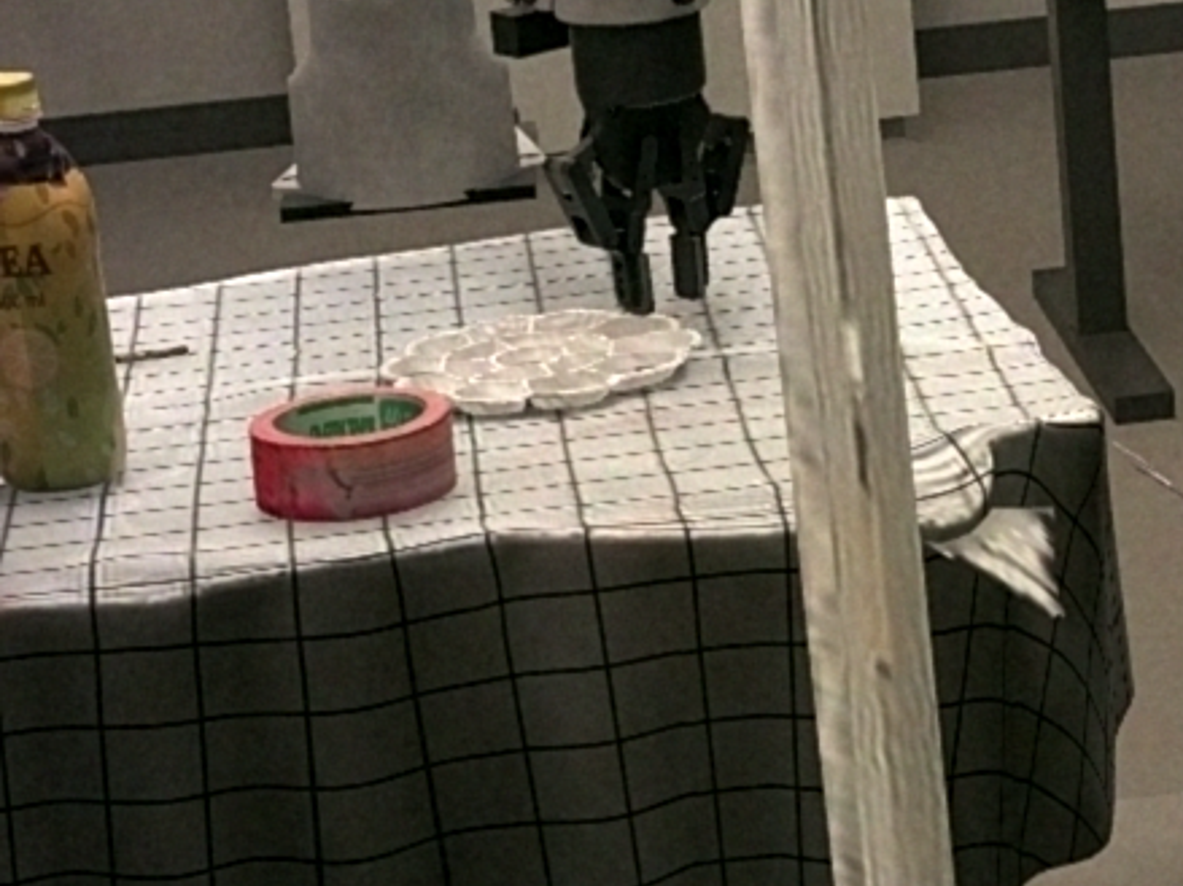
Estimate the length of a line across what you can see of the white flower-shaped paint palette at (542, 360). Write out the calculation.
True size ≈ 17.7 cm
Opposite edges: (382, 377), (697, 345)
Size in the image = √((697 - 382)² + (377 - 345)²) = 317 px
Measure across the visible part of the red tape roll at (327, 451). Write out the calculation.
True size ≈ 10.4 cm
Opposite edges: (251, 464), (454, 445)
Size in the image = √((454 - 251)² + (464 - 445)²) = 204 px
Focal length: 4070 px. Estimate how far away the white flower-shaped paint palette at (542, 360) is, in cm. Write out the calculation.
Depth = focal length · true size / size in the image = 4070 · 17.7 / 317 = 227.3 cm
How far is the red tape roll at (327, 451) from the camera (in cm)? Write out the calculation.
Depth = focal length · true size / size in the image = 4070 · 10.4 / 204 = 207.5 cm
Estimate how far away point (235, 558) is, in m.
2.02
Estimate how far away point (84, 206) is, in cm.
212.5
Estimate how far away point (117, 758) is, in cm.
200.3
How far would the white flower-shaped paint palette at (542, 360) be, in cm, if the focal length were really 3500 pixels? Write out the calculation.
Depth = focal length · true size / size in the image = 3500 · 17.7 / 317 = 195.4 cm
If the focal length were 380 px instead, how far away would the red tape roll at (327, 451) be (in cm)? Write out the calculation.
Depth = focal length · true size / size in the image = 380 · 10.4 / 204 = 19.4 cm
